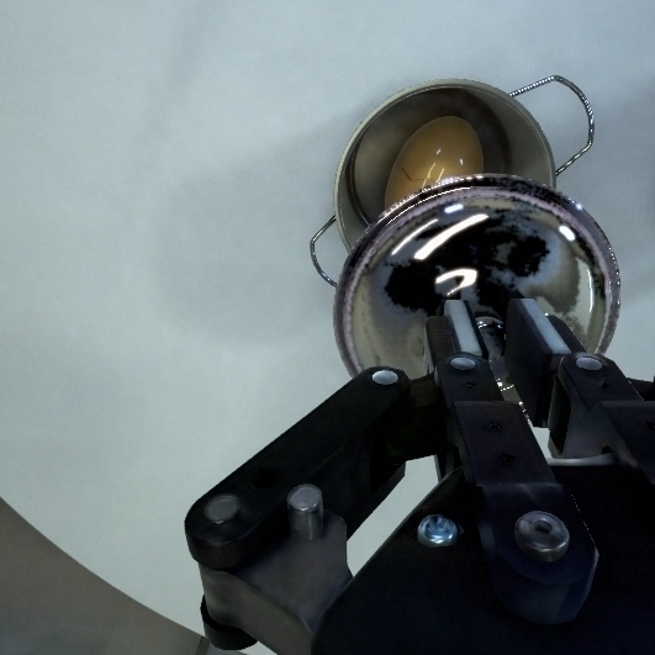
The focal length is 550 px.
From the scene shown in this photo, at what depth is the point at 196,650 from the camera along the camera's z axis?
1.17m

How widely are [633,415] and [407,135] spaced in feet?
0.75

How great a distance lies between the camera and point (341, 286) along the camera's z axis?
18.1 centimetres

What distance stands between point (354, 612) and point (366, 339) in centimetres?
11.5

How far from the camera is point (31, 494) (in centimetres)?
41.4

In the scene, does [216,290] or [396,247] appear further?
[216,290]

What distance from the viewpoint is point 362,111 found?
28.8cm

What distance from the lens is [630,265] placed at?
12.37 inches

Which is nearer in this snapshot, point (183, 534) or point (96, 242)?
point (96, 242)

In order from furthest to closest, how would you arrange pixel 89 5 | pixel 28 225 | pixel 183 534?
pixel 183 534, pixel 28 225, pixel 89 5

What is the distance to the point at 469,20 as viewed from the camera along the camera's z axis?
267 millimetres

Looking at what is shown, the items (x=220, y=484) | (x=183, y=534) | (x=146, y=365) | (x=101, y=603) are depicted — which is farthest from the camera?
(x=101, y=603)

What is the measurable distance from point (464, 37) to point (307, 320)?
0.573ft

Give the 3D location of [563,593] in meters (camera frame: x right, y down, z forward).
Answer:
(0.028, 0.031, 0.063)

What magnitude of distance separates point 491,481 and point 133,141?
0.928 feet

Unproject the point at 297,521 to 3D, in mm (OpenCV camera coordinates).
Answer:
(-5, 30, 85)

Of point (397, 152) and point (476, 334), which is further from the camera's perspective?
point (397, 152)

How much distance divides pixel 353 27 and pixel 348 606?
0.27m

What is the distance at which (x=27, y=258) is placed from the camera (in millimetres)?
334

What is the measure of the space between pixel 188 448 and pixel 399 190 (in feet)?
0.77

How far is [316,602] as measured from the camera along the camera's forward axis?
7.7cm

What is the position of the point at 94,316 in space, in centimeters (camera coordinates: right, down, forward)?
(-14.4, -0.7, 34.8)

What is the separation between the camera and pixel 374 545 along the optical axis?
0.42 meters
